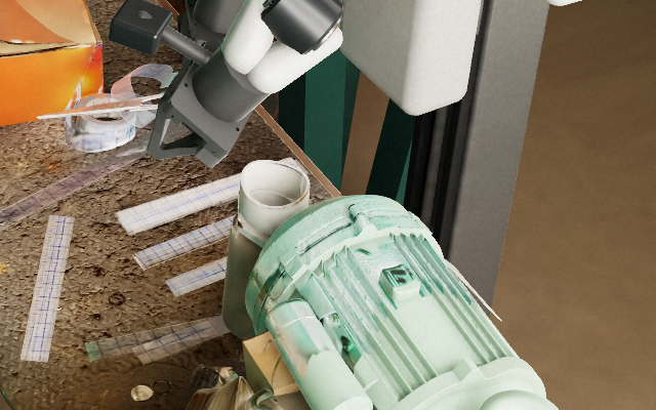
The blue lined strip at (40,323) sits 1.84m from the camera.
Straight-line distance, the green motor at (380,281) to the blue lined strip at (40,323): 0.41m.
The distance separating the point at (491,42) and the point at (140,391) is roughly 0.66m.
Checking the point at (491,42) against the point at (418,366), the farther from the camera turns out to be the point at (491,42).
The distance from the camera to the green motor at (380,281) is 1.64m.
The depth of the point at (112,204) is 2.00m.
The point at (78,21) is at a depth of 2.08m.
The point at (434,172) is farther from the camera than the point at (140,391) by 0.53m.
